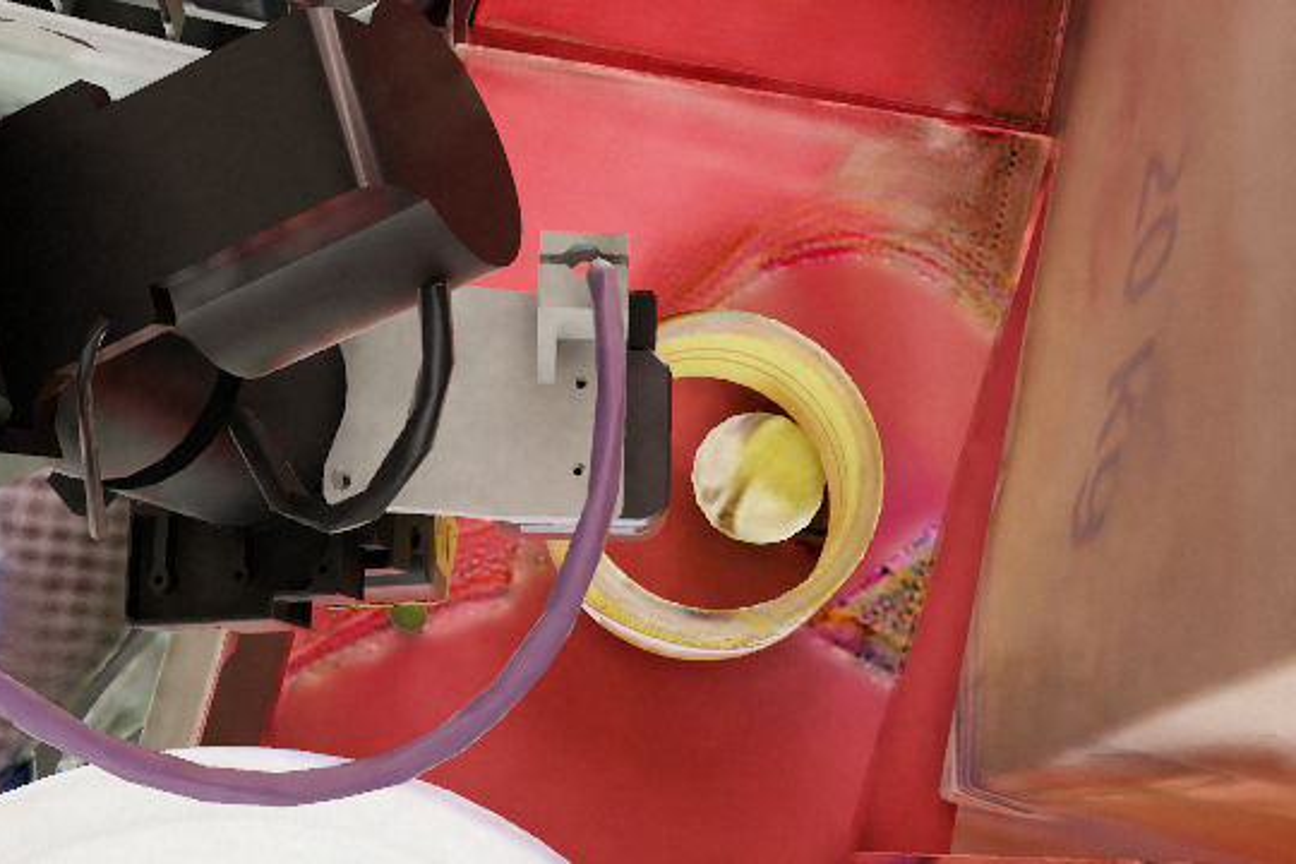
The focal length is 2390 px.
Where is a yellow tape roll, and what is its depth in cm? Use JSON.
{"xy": [798, 387], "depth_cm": 67.0}
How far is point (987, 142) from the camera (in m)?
0.717
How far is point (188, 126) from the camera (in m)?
0.436
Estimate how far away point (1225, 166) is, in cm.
51.5
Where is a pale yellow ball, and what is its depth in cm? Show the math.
Location: (759, 476)
Endpoints: (696, 490), (823, 465)
Span in the image = sqrt((823 - 696)^2 + (490 - 465)^2) = 129 px
True span ≈ 3.6 cm
Distance from the camera = focal length * true span / span in the image = 2390 * 3.6 / 129 = 66.7 cm
